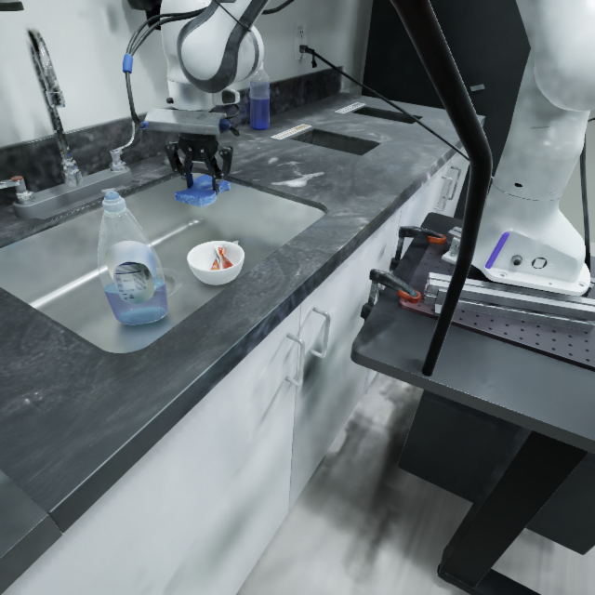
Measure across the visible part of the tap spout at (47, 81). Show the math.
Physical size ≈ 23.4 cm
Endpoints: (29, 22), (71, 156)
Size in the image = √((71 − 29)² + (156 − 22)²) = 140 px
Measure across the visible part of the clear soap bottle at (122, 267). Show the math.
Physical size ≈ 10.1 cm
Endpoints: (98, 272), (159, 260)
Size in the image = √((159 − 98)² + (272 − 260)²) = 62 px
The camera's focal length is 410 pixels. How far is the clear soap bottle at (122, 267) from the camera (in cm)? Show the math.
Distance = focal length × physical size ÷ size in the image = 410 × 10.1 ÷ 62 = 66.8 cm
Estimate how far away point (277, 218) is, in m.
0.941
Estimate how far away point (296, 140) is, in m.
1.191
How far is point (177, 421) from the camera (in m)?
0.463
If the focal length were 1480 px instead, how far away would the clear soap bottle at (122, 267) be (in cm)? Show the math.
Distance = focal length × physical size ÷ size in the image = 1480 × 10.1 ÷ 62 = 241.1 cm
